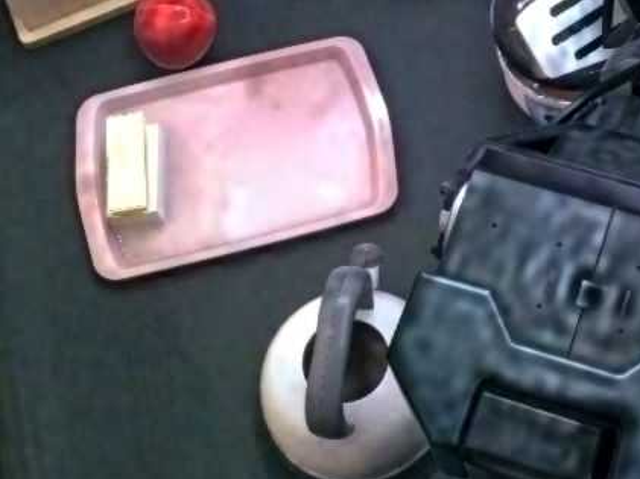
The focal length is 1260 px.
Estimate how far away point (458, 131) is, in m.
0.924
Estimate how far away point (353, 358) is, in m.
0.843
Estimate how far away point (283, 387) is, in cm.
77.6
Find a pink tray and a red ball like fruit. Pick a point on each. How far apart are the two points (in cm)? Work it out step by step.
Pink tray: at (292, 116), depth ≈ 93.3 cm
Red ball like fruit: at (171, 35), depth ≈ 91.6 cm
Offset across the image ≈ 10.4 cm
Depth offset = 93.3 − 91.6 = 1.7 cm
Straight-line distance = √(offset across the image² + depth offset²) = √(10.4² + 1.7²) = 10.5 cm
